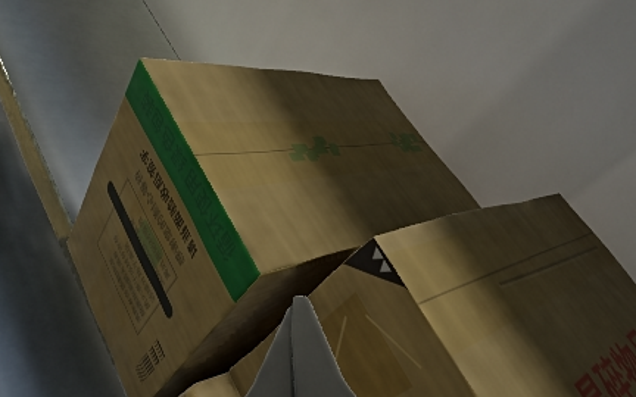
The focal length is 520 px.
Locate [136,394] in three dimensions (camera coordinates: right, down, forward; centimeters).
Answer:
(-11.7, 12.6, 33.0)

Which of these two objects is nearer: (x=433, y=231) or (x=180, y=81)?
(x=433, y=231)

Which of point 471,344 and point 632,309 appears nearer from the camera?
point 471,344

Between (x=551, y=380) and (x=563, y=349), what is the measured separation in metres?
0.02

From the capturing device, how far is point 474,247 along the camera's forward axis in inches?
9.39

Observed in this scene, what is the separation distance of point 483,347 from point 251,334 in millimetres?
160

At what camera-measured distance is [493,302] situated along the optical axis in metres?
0.22

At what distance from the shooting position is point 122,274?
32.2 cm

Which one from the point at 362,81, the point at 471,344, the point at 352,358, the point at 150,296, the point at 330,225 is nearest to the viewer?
the point at 471,344

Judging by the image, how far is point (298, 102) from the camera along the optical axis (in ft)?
1.11

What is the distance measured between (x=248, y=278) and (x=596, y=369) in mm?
159

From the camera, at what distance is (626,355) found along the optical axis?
25.2 centimetres

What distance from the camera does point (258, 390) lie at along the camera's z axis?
0.08 m

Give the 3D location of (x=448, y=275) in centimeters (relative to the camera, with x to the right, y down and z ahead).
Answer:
(5.3, 3.2, 21.4)

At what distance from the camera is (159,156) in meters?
0.28

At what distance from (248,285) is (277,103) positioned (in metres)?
0.13

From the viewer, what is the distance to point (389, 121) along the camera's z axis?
397 millimetres

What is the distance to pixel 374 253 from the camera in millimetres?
206

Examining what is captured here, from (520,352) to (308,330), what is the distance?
0.471 feet

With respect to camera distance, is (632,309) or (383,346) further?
(632,309)

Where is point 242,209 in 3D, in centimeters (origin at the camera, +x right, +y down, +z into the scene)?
(-3.7, 0.5, 24.9)

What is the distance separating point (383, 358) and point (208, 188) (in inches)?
4.44

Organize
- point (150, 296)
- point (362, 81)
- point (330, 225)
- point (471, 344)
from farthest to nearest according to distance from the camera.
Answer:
1. point (362, 81)
2. point (150, 296)
3. point (330, 225)
4. point (471, 344)
